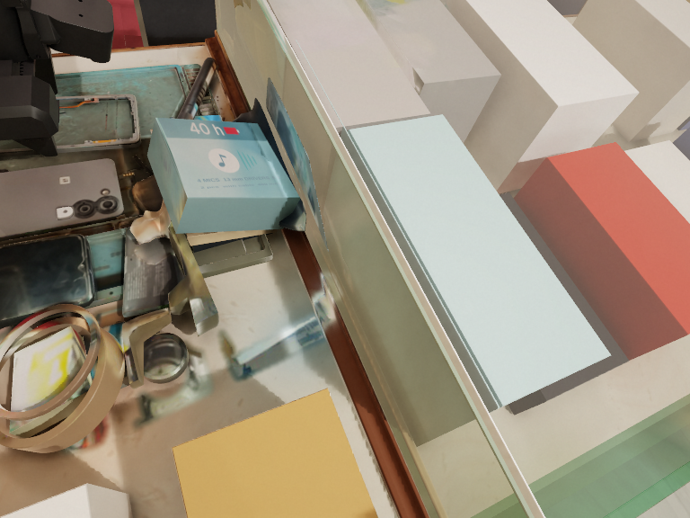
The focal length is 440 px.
<question>Looking at this photo, what's the depth of the light blue box near (238, 192), in centimetres? A rough figure will do. Reply in plain English.</question>
<answer>Roughly 36 cm from the viewpoint.</answer>
<question>What's the depth of the brown tape roll near (101, 384) in this frame, in centimetres? A rough figure will do. Reply in plain English.</question>
<answer>Looks like 30 cm.</answer>
<question>With point (83, 513) as zero, what's the depth of point (27, 123), in centimetres? A rough figure will do. Reply in plain English.</question>
<answer>Point (27, 123) is farther by 12 cm.</answer>
